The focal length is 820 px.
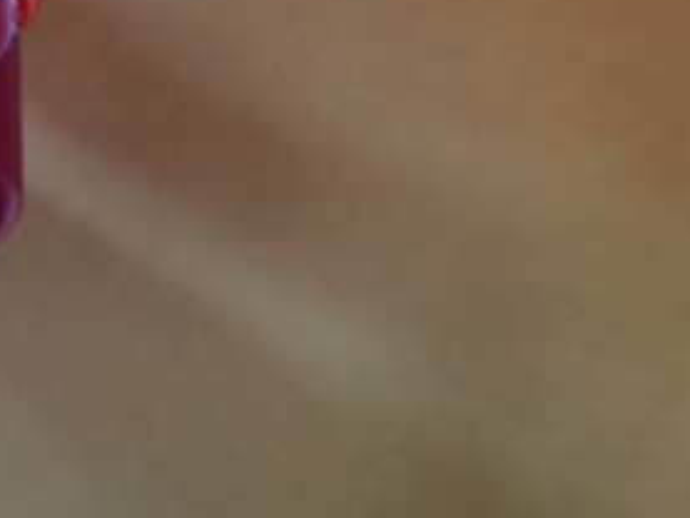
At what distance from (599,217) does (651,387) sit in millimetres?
83

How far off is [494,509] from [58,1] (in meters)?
0.289

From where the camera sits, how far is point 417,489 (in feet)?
0.887

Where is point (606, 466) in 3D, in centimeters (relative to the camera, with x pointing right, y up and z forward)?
(9.4, -7.5, 28.8)

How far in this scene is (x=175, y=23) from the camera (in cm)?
38.9

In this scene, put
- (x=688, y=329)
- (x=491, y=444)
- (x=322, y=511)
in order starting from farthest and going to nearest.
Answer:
(x=688, y=329) → (x=491, y=444) → (x=322, y=511)

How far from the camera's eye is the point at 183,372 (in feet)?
0.925

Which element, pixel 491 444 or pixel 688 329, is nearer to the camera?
pixel 491 444

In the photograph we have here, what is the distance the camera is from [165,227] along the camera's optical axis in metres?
0.318

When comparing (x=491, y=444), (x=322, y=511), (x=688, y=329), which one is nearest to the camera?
(x=322, y=511)

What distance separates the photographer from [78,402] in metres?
0.269

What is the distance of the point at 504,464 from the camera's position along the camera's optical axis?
0.924ft

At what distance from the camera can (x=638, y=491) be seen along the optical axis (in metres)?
0.284

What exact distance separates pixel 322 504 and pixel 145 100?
0.622 feet

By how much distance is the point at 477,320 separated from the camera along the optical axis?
318mm

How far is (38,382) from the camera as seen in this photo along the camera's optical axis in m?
0.271

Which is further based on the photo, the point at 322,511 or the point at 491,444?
the point at 491,444

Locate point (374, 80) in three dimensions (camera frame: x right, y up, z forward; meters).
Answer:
(0.014, 0.079, 0.390)

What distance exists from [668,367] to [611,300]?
0.115 feet

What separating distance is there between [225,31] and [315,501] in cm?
22.8

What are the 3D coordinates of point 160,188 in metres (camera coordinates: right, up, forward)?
(-0.072, 0.026, 0.330)

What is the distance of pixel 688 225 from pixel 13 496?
296 mm
